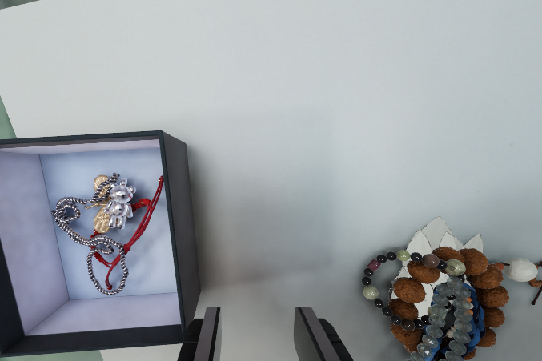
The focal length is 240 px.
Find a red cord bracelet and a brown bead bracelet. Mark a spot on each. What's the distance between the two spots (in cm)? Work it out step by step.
Red cord bracelet: at (138, 230), depth ≈ 15.1 cm
Brown bead bracelet: at (475, 258), depth ≈ 16.9 cm
Difference across the image ≈ 23.3 cm
Depth difference = 16.9 - 15.1 = 1.8 cm
Distance = sqrt(difference across the image^2 + depth difference^2) = sqrt(23.3^2 + 1.8^2) = 23.4 cm
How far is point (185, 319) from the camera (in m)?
0.133
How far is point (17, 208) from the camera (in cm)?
14.6
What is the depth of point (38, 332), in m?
0.149
